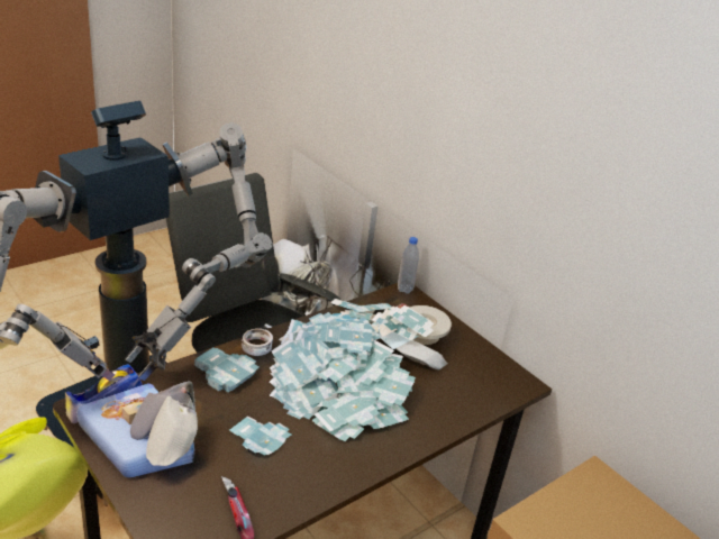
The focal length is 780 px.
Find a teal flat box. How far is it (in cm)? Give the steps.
Pixel: (362, 343)
Endpoints: (320, 336), (371, 336)
Size in the image = 371 - 320 = 51 px
True size ≈ 16.2 cm
Distance = focal length · true size / size in the image = 780 · 16.2 / 51 = 247.8 cm
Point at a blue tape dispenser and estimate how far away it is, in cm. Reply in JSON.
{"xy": [118, 387], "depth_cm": 216.7}
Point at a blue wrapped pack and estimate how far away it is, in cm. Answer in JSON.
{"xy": [126, 456], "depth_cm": 197.3}
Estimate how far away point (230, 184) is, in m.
3.07
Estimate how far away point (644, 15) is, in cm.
193.3
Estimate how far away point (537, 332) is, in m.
2.50
